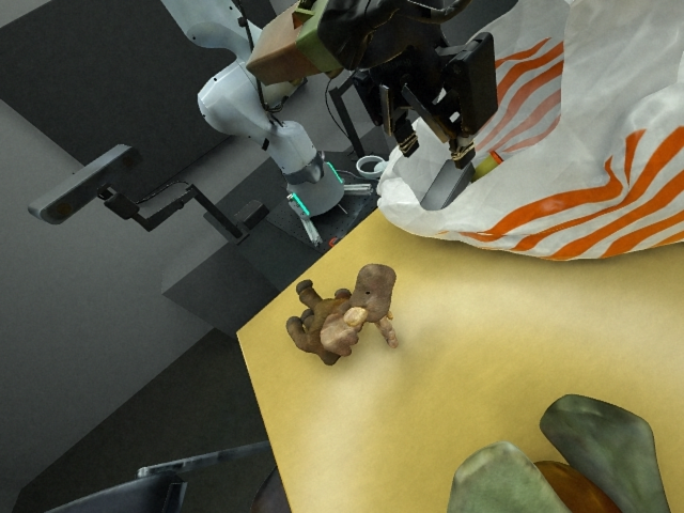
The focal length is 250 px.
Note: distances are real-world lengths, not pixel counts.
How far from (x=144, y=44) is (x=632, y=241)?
198.9 cm

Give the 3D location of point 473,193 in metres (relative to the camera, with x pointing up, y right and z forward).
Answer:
(0.081, 0.172, 0.327)

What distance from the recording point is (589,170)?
253 mm

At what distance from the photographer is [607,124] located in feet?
0.772

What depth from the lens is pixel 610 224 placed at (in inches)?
10.40

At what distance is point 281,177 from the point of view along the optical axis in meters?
1.224

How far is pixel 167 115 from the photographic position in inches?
57.04

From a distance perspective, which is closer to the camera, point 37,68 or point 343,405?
point 343,405

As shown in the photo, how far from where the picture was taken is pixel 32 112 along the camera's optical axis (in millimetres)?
1200

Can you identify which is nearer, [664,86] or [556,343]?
[664,86]

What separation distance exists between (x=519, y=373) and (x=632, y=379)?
0.087 meters

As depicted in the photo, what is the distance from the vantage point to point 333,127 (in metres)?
2.035

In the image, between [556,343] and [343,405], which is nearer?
[556,343]

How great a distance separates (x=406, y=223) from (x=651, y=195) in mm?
252

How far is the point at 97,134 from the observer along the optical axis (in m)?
1.338

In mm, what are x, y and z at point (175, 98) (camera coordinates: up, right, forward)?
(901, -950, 1438)

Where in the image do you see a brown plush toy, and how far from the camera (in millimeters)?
(366,300), 299 millimeters

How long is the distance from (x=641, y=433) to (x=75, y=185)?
2.246ft
